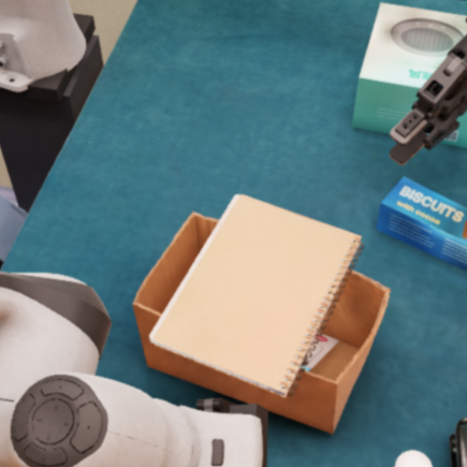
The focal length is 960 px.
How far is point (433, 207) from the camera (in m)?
1.219
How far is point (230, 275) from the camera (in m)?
1.032
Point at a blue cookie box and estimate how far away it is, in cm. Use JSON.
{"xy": [435, 235], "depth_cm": 120.8}
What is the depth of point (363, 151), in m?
1.352
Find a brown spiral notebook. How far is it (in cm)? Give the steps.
Position in the image: (246, 311)
Edge pixels: (195, 260), (323, 322)
Apparent size = √((323 − 195)² + (322 − 260)²) = 142 px
Real size ≈ 15.8 cm
Depth = focal length × real size ÷ apparent size = 960 × 15.8 ÷ 142 = 106.8 cm
